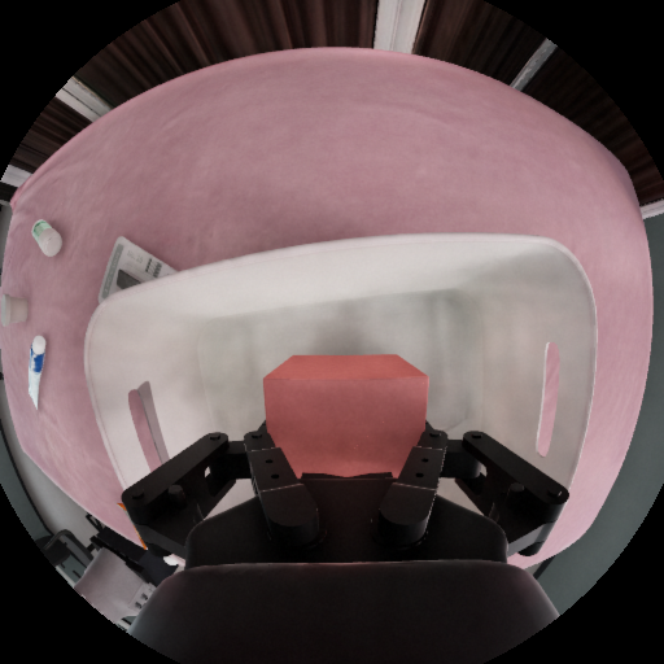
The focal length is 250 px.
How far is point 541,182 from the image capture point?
165 millimetres

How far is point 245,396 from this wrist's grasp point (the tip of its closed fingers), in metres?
0.090

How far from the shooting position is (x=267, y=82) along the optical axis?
0.171 meters

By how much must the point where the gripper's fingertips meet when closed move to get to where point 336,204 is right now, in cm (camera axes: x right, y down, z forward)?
(-0.4, -15.4, 3.6)

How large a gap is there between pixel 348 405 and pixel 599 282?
0.324 meters

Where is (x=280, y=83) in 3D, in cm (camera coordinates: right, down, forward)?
(-5.5, -26.6, 17.1)

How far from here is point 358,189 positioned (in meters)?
0.177

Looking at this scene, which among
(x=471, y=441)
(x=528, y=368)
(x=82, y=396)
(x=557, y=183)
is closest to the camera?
(x=471, y=441)

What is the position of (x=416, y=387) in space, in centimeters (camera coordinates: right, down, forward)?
(3.6, 2.3, 10.1)

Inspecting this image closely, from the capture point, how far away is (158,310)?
11.4cm

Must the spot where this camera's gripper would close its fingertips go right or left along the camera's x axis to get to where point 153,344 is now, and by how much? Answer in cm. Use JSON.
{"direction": "left", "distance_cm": 12.0}

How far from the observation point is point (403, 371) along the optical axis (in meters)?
0.111

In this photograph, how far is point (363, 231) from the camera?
17.9 cm

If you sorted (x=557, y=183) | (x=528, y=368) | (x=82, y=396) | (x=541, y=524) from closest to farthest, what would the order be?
(x=541, y=524) < (x=528, y=368) < (x=557, y=183) < (x=82, y=396)

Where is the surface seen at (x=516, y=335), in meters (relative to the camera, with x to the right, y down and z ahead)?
(0.117, 0.002, 0.129)

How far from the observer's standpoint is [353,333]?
0.182 meters

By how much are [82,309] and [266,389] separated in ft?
0.971

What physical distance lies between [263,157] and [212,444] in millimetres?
219

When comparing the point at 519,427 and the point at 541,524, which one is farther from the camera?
the point at 519,427

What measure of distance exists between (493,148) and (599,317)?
0.223m

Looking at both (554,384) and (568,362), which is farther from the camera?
(554,384)

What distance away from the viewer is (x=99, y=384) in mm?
88

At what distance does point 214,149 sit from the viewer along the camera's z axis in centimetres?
17.9

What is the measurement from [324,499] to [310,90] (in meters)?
0.315

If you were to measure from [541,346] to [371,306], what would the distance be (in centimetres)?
11.8

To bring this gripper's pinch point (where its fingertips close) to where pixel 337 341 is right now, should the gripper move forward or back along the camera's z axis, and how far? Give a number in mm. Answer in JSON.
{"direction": "forward", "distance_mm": 41}

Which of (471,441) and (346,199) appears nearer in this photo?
(471,441)
